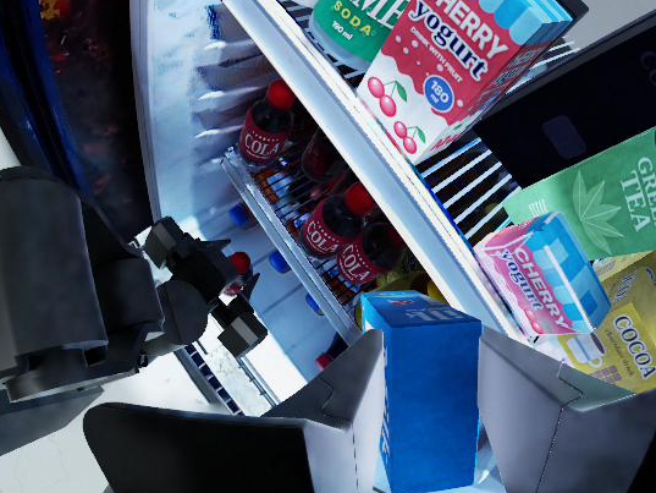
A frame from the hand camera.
Need depth of the red capped cola bottle @ [270, 136] from the camera. Report lengths in m. No need to be exact. 0.38
Say the depth of the blue milk carton @ [434, 425]. Report lengths in m. No need to be exact. 0.09
From this vantage point, how far off is point [623, 109] (m)? No need to be exact. 0.15
